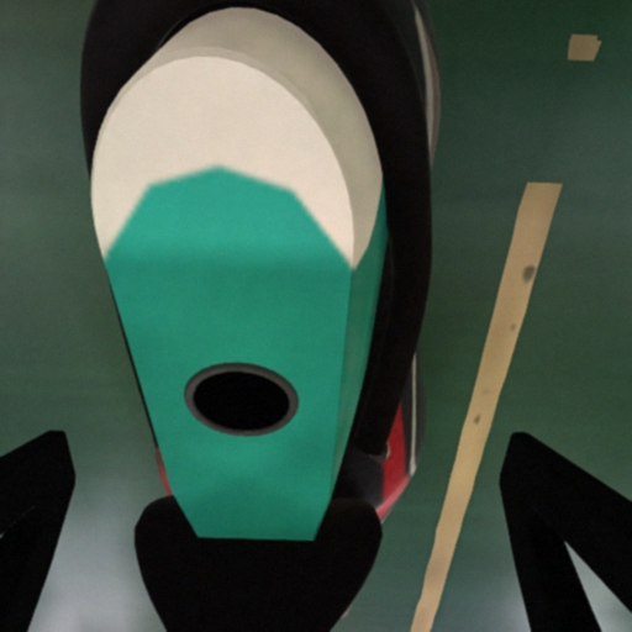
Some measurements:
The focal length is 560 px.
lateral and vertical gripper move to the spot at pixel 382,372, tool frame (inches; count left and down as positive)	-0.7, -0.6
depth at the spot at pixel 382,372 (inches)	4.4
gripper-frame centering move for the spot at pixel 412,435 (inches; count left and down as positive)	-1.2, 0.7
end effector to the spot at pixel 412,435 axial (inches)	1.0
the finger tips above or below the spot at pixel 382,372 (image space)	below
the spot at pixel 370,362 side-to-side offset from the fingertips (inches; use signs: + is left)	-0.7
